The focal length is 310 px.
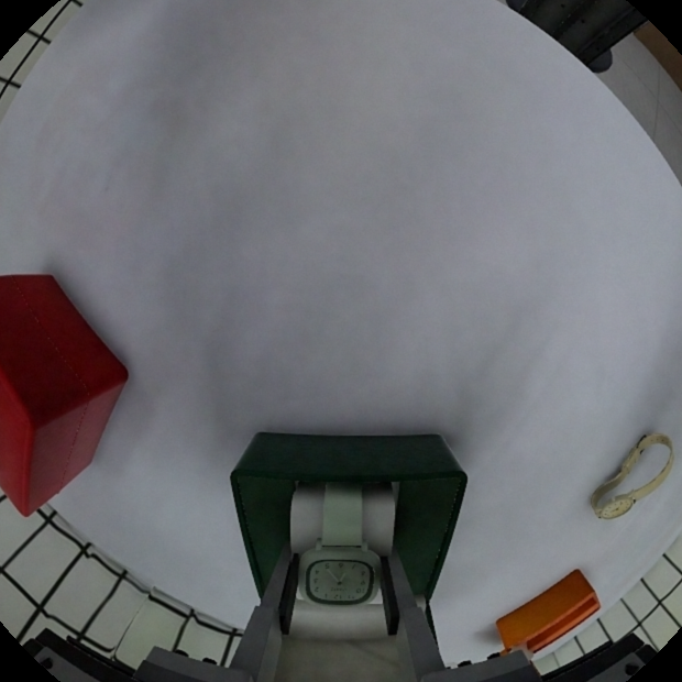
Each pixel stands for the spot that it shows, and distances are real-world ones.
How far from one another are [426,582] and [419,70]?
0.289 metres

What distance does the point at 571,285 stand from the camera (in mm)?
138

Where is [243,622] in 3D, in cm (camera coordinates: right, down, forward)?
(-9.7, 27.7, 19.9)

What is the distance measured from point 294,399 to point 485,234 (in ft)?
0.419

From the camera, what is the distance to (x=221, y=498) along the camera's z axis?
16.5 centimetres

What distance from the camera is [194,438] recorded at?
157 mm

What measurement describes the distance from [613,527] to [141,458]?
42.3cm

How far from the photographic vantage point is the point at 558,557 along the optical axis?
7.16 inches

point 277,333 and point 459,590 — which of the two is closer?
point 277,333

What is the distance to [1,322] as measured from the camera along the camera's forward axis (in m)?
0.082

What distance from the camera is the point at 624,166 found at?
0.120 metres

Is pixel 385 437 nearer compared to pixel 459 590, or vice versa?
pixel 385 437

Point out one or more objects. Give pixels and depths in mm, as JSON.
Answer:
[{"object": "red watch box", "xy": [31, 416], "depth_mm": 75}, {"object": "orange watch box", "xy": [548, 617], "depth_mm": 161}, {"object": "pale green watch", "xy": [323, 583], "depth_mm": 99}, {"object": "white watch cushion", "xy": [380, 539], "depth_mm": 106}, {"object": "cream watch", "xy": [608, 509], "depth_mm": 143}]

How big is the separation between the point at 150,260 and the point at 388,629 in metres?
0.197

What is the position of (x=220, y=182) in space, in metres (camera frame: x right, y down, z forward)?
(-0.061, -0.080, 0.131)

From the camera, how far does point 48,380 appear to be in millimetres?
94

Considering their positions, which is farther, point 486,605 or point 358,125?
point 486,605

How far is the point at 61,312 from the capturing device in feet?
0.413
